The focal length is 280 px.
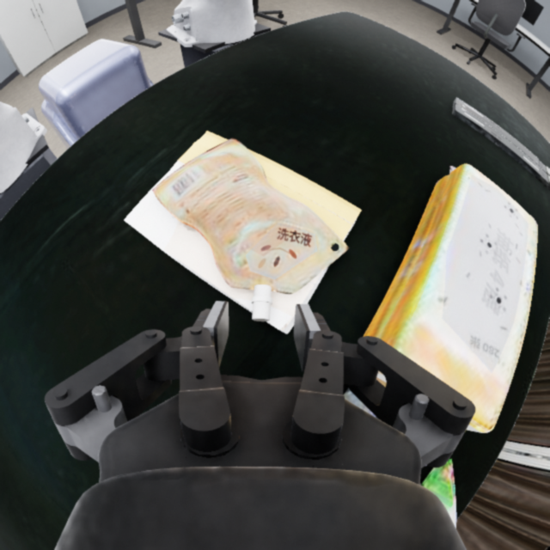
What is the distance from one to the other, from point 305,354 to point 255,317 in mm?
109

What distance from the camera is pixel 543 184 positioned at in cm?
35.0

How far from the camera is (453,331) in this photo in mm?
189

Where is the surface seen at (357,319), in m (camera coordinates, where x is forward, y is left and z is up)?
(0.255, -0.079, -0.042)

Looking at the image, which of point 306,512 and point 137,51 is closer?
point 306,512

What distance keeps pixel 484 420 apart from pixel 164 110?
1.719 ft

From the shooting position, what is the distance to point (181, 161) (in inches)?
11.91

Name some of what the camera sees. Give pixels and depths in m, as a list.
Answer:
- orange spout pouch (243, 208): 0.252 m
- dark grey rectangular slab (500, 139): 0.357 m

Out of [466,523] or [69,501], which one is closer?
[69,501]

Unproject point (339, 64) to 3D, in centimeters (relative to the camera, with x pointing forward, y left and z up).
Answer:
(40.1, -11.8, 38.3)

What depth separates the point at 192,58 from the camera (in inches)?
18.25

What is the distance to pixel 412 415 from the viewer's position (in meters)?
0.074

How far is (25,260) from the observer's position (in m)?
0.256

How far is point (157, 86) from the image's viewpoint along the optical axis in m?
0.361

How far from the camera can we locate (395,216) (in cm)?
29.4

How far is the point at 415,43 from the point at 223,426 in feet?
2.827

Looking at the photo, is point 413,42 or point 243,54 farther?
point 413,42

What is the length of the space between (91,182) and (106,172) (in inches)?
0.97
